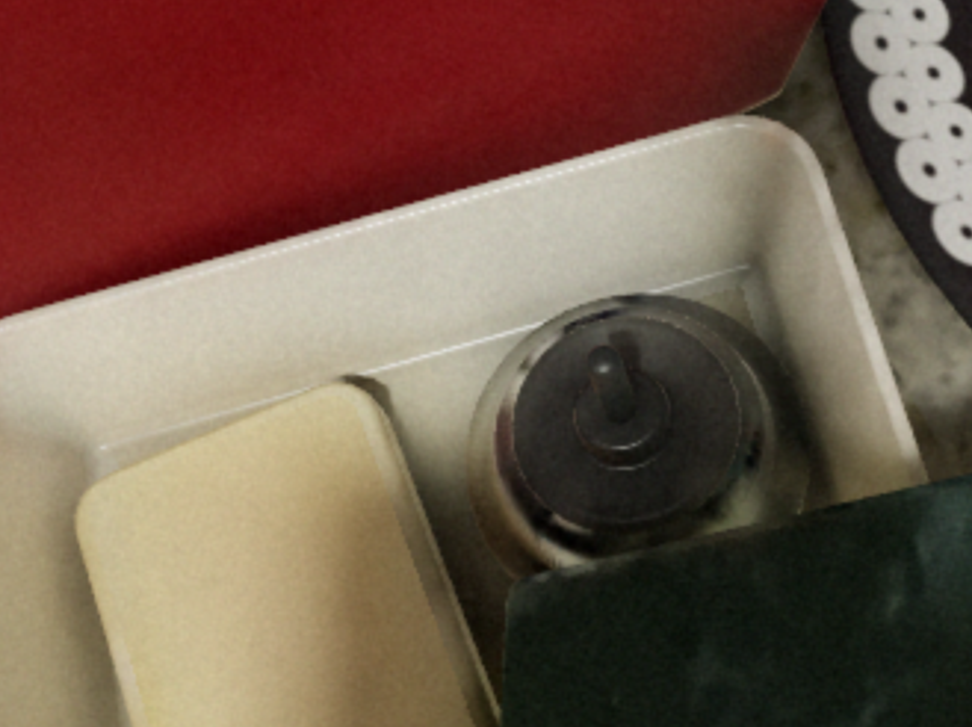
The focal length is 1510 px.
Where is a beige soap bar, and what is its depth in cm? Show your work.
Location: (246, 536)
Opposite edges: (130, 711), (454, 589)
Size in the image = √((454 − 130)² + (711 − 589)²) = 346 px
True size ≈ 5.9 cm
Depth = focal length × true size ÷ size in the image = 1510 × 5.9 ÷ 346 = 25.7 cm
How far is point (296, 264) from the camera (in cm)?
26.5
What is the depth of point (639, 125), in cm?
29.1
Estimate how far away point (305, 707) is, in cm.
25.8
